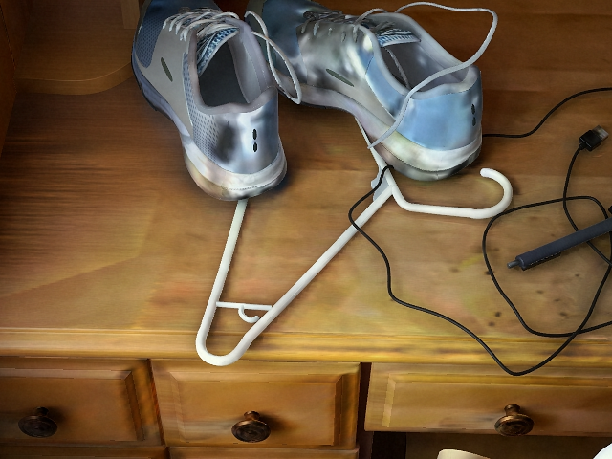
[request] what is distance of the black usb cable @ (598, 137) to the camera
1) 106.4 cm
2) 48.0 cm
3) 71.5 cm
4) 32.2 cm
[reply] 1
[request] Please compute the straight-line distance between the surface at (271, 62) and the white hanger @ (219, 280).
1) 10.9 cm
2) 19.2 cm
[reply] 2
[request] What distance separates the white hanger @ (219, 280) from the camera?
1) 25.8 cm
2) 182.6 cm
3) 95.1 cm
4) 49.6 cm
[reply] 3
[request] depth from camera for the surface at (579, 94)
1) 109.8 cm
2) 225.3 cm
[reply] 1
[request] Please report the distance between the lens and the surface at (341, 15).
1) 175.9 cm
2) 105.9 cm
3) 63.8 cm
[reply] 2
